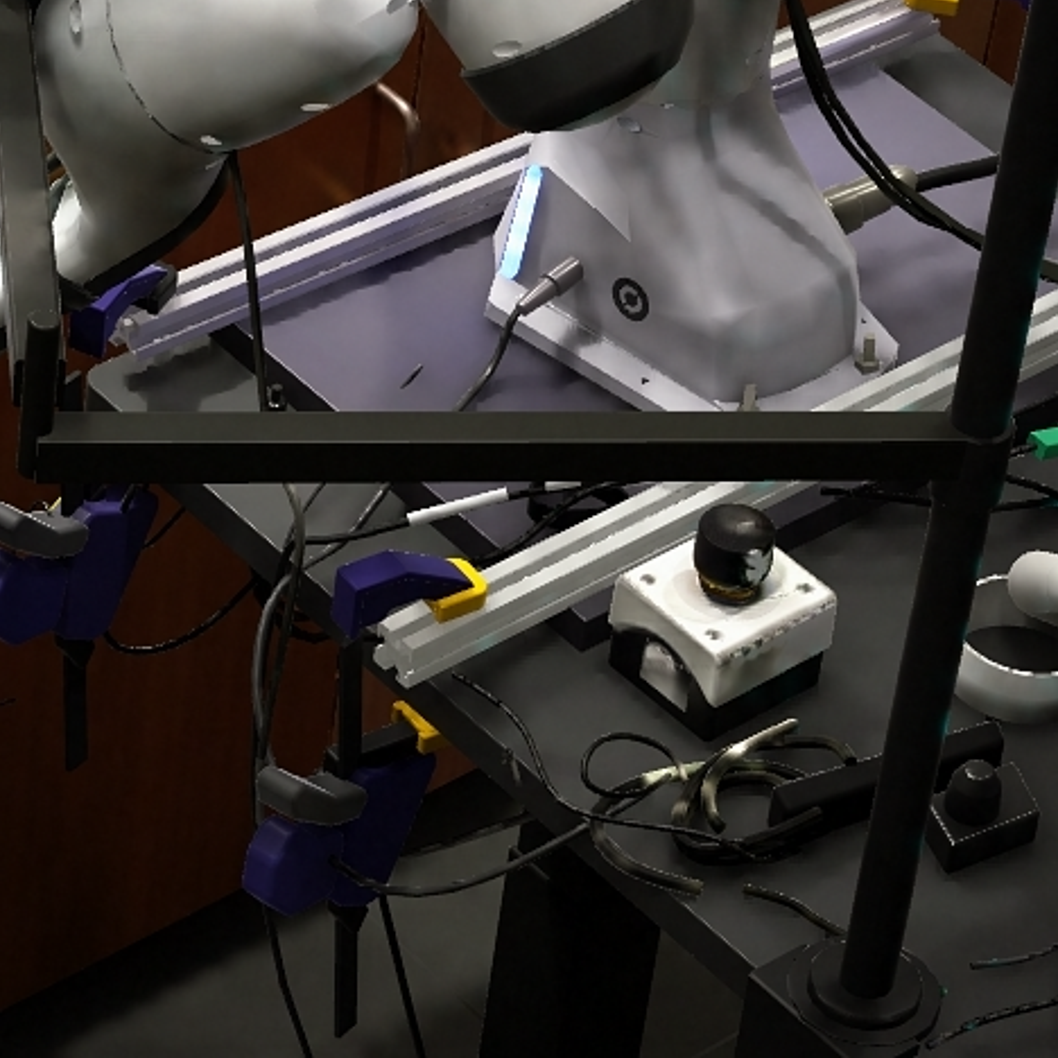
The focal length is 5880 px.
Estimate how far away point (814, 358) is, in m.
2.976
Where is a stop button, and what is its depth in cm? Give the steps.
Location: (672, 629)
Edges: (644, 692), (797, 563)
Size in pixels = √((797 − 644)² + (692 − 563)²) = 200 px
True size ≈ 9.7 cm
Depth = focal length × true size / size in pixels = 5880 × 9.7 / 200 = 285.2 cm
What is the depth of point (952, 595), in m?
2.517
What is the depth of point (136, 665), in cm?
354.4
